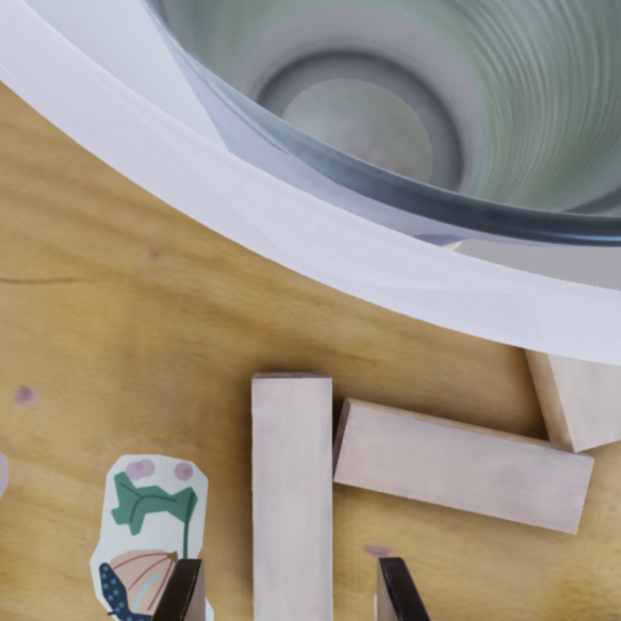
**Is the wooden block located at x=365, y=455 located at the right of the gripper, in this picture? True or false?**
true

**Nearest to the fingers out of the light wooden block located at x=281, y=473 and the surface at x=86, y=561?**
the light wooden block located at x=281, y=473

**How far back from the lens is the wooden block located at x=365, y=455?**
151 millimeters

**how far in front of the tool tip is the surface at x=173, y=424, along the approach**
35 millimeters

**Does reaching the surface at x=173, y=424 mean moving the hand left or right?**
left

**Tool frame: the surface at x=173, y=424's up/down offset from the tool axis?**
34 millimeters up

